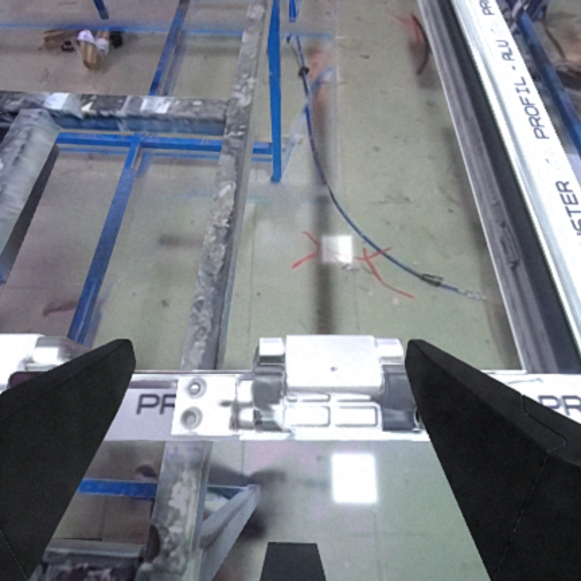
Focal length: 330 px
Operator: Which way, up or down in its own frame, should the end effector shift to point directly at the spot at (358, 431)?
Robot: down
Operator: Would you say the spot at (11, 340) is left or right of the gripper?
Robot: left
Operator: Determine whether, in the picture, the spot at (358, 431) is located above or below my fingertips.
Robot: below
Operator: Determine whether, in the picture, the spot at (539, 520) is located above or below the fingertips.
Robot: below
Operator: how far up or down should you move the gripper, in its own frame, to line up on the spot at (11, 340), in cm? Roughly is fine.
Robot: down by 8 centimetres
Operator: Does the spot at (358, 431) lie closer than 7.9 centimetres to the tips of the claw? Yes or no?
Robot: no
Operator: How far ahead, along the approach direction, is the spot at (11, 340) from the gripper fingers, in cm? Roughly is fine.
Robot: 14 centimetres
